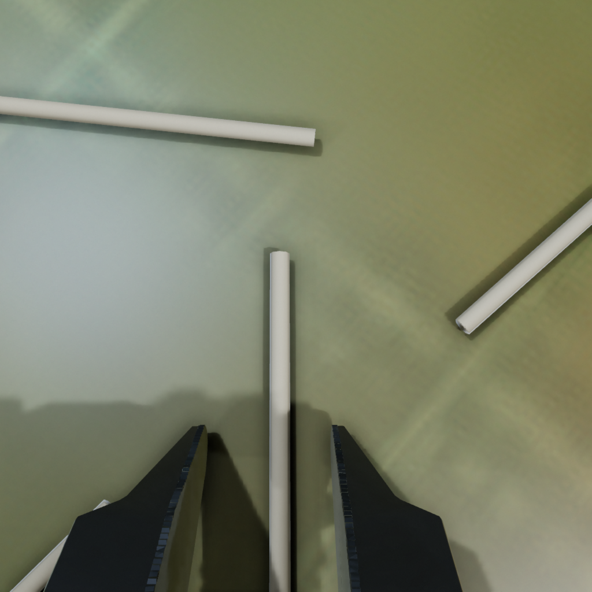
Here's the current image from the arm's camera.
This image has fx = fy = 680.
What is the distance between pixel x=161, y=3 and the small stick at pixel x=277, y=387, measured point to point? 3.4 in
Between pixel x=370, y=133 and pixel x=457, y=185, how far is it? 0.8 in
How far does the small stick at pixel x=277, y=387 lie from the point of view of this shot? 4.9 in
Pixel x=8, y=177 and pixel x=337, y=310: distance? 2.9 in
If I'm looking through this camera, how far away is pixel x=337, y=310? 5.2 in
